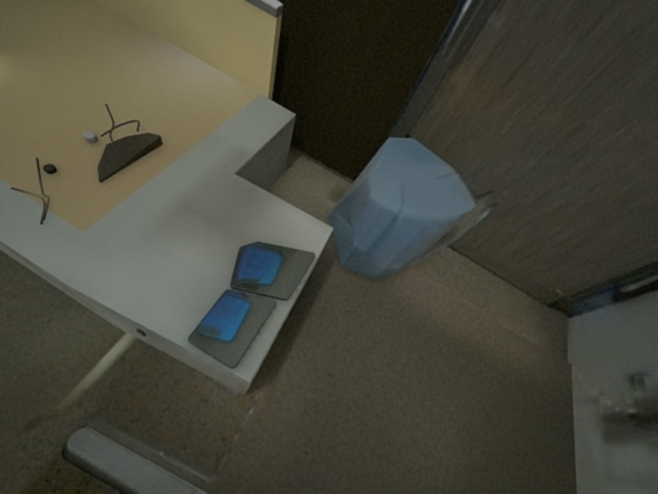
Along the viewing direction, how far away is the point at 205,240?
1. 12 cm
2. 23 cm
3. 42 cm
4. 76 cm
4
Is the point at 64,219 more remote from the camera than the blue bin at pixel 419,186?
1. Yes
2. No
2
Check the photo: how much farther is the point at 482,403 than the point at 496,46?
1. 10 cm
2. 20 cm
2
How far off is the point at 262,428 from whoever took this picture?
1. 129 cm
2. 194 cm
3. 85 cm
3
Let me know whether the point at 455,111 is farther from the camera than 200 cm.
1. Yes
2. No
2
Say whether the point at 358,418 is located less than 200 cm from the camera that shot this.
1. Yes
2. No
1
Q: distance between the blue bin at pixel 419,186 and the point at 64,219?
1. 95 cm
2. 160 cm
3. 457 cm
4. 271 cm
1
